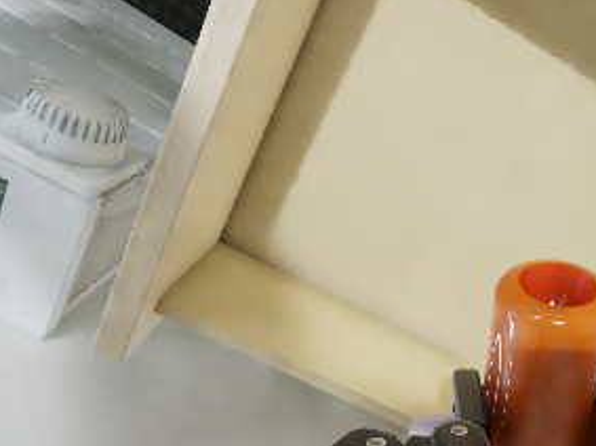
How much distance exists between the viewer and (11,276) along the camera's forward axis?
0.449 meters

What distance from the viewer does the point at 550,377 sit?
116mm

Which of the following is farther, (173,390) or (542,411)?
(173,390)

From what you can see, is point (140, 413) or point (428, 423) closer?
point (428, 423)

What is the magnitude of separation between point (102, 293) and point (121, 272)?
8.27 inches

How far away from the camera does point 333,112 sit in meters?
0.400

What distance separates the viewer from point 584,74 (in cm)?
34.3

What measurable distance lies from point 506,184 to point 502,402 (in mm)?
284

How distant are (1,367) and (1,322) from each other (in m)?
0.042

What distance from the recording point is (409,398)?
14.91 inches

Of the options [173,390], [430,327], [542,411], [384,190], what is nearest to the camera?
[542,411]

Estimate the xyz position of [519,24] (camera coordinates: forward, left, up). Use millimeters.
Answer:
(345, -145, 130)

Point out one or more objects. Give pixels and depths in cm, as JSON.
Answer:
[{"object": "thermostat knob", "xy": [83, 116], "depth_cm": 41.1}]

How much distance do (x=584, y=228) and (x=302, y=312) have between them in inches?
8.79

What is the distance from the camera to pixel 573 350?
109mm

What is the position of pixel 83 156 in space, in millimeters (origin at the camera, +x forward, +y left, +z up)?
(419, 135, 42)

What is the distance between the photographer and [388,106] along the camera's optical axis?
1.272 feet

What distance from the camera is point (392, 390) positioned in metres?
0.380
